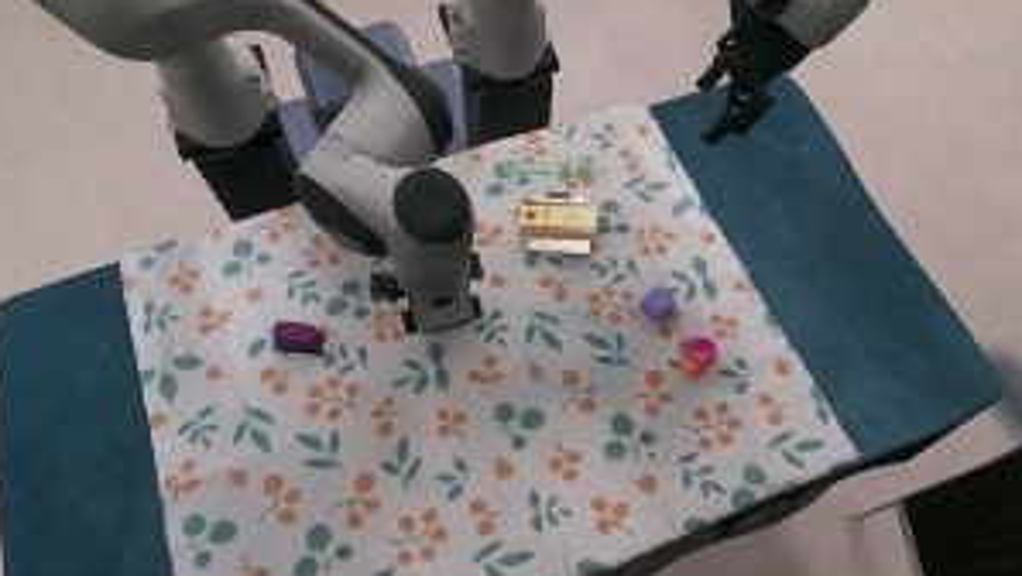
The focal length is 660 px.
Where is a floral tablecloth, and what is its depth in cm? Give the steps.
Pixel: (354, 481)
Edge pixels: (161, 514), (743, 271)
Span in the image = √((743 - 161)² + (514 - 271)²) = 631 px
Real span ≈ 91.0 cm
Depth = focal length × real span / span in the image = 660 × 91.0 / 631 = 95.2 cm
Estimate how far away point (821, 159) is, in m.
1.137
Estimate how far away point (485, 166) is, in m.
1.108
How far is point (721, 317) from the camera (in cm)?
100.7
